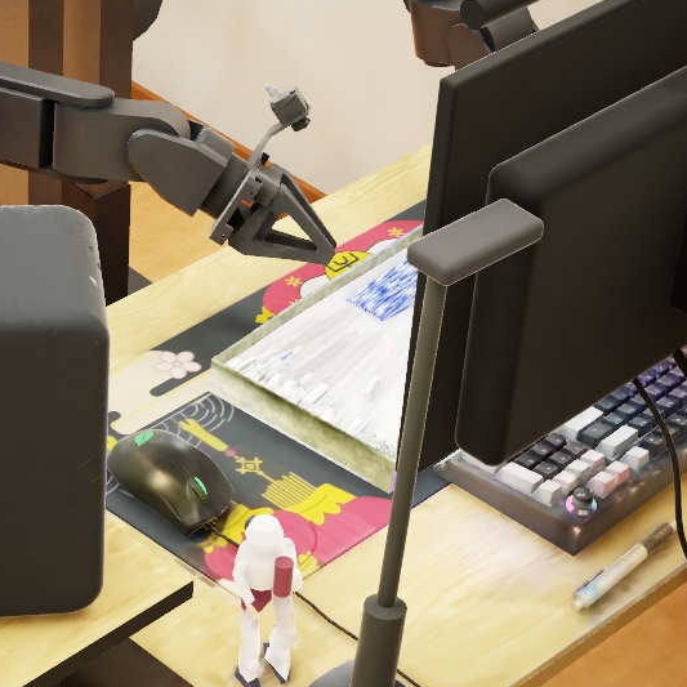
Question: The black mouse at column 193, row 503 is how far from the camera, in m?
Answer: 1.99 m.

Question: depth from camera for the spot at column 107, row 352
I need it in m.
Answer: 1.61 m.

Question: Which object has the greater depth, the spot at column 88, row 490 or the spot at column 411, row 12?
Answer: The spot at column 411, row 12.

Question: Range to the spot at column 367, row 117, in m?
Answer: 3.51 m.

